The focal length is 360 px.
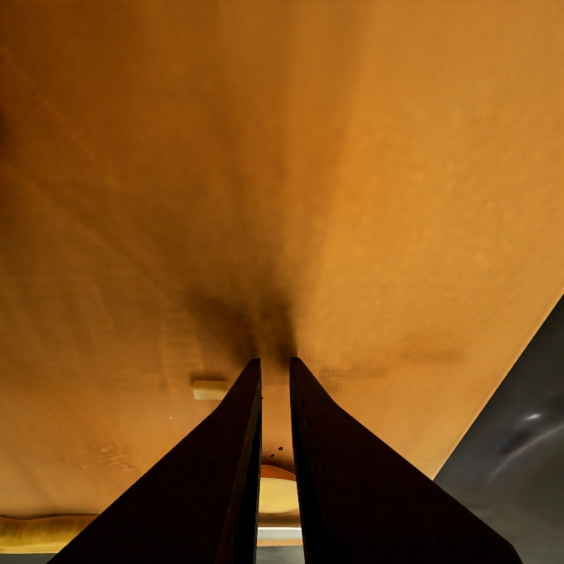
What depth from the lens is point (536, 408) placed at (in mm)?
157

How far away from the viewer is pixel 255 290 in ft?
0.319

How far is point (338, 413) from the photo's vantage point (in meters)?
0.074

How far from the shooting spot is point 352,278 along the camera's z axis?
0.315 feet

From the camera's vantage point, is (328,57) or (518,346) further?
(518,346)

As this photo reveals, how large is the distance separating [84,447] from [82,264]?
9.2cm

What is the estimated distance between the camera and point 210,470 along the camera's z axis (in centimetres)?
5.6

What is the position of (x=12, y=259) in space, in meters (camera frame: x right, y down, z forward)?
(-0.066, -0.005, 0.088)

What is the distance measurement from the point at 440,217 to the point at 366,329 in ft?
0.127

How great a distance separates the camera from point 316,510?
8.7cm

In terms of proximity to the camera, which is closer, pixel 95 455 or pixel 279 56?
pixel 279 56

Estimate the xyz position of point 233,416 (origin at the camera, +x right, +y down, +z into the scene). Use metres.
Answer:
(-0.010, 0.027, 0.073)

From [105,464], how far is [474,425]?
16.2cm

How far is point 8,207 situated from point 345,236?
0.076 metres

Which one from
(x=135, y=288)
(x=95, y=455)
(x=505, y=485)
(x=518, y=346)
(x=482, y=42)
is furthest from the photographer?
(x=505, y=485)

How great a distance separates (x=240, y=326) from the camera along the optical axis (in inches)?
4.15

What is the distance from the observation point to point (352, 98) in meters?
0.069
